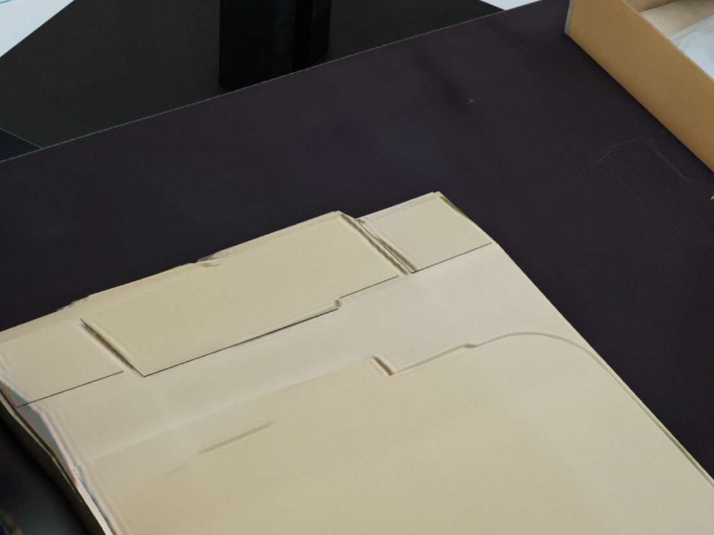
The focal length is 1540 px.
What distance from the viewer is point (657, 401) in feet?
3.358

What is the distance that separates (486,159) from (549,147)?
53 millimetres

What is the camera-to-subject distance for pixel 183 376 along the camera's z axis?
3.163 ft

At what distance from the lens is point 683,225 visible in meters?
1.146

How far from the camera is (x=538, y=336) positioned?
3.338 feet

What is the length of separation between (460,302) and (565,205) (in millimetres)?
161

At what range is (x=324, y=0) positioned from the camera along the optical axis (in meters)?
2.003

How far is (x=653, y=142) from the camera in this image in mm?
1211

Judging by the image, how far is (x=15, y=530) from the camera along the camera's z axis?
91.5cm

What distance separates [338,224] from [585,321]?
0.184 meters

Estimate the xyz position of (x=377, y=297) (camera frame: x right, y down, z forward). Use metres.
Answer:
(0.014, 0.020, 1.030)

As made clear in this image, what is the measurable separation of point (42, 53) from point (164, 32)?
166 millimetres

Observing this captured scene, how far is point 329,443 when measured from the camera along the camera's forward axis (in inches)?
36.83

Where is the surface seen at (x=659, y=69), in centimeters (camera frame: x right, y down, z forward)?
(23.7, -15.5, 120.4)

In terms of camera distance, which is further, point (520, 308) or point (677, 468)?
point (520, 308)

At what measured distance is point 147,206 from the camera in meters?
1.116

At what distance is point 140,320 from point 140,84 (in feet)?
3.465

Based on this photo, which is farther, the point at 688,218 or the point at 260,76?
the point at 260,76

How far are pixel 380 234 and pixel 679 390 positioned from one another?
230mm

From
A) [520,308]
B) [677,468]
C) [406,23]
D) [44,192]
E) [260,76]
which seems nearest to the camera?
[677,468]

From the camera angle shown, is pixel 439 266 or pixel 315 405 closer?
pixel 315 405

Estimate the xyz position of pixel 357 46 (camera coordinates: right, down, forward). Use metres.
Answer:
(0.000, -0.300, 2.095)

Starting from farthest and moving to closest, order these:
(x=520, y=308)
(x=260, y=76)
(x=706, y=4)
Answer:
(x=260, y=76) → (x=706, y=4) → (x=520, y=308)
